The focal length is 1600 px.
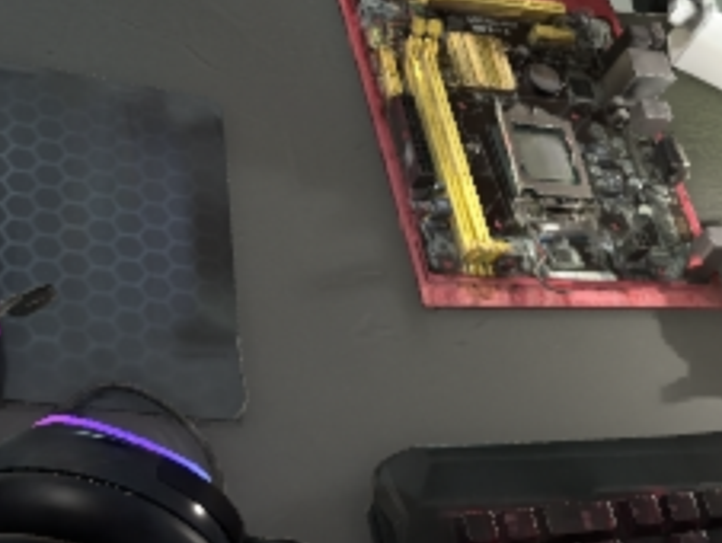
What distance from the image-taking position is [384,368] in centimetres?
75.2

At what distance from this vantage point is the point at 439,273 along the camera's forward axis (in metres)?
0.789

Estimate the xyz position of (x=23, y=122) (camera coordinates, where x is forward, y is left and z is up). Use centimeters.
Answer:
(74.1, 15.5, 6.9)

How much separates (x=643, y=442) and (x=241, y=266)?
0.205 meters

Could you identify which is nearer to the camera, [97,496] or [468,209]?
[97,496]

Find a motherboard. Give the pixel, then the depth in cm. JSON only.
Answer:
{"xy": [468, 186], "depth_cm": 82.3}

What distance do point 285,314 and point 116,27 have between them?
176 millimetres

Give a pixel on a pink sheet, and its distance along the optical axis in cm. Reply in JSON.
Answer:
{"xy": [477, 298], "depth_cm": 79.4}

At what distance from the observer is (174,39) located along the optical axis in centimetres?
81.1

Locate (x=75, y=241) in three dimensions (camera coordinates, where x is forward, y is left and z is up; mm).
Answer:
(717, 127, 14)

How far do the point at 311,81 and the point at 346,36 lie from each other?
44 millimetres

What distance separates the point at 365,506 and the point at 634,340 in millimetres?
196

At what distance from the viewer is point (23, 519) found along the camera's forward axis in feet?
1.828

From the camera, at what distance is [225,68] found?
81.4cm

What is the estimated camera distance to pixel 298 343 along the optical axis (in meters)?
0.739

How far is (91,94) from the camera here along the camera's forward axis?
2.514 feet

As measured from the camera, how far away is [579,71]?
0.918 meters
